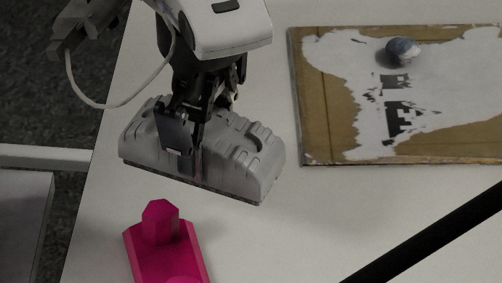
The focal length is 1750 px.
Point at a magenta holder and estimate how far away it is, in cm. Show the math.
Location: (161, 275)
Endpoints: (132, 271), (201, 252)
Size in the image = sqrt((201 - 132)**2 + (271 - 252)**2) = 72 px
Physical size ~ 6.5 cm
Distance from the camera = focal length * physical size / size in the image = 1750 * 6.5 / 72 = 158.0 cm
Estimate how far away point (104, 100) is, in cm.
284.3
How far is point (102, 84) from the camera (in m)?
2.871
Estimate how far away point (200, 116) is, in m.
1.481
